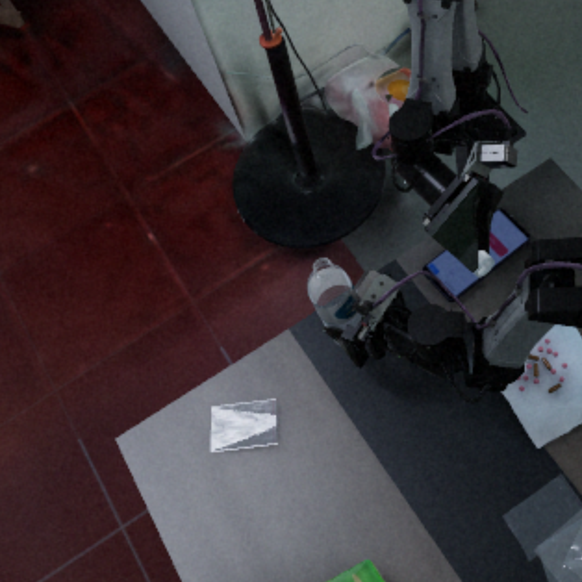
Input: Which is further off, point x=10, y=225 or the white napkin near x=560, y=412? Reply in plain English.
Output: Depth comparison of point x=10, y=225 and the white napkin near x=560, y=412: the farther is point x=10, y=225.
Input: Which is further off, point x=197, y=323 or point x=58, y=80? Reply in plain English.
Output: Depth comparison of point x=197, y=323 and point x=58, y=80: the farther is point x=58, y=80.
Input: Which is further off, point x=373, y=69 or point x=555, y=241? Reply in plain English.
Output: Depth comparison of point x=373, y=69 and point x=555, y=241: the farther is point x=373, y=69.
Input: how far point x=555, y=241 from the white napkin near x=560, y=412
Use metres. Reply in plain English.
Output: As the crow flies, point x=555, y=241 to the white napkin near x=560, y=412 is 0.36 meters.
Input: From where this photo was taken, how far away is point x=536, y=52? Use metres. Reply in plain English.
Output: The range from the camera to point x=536, y=52 is 2.57 meters.
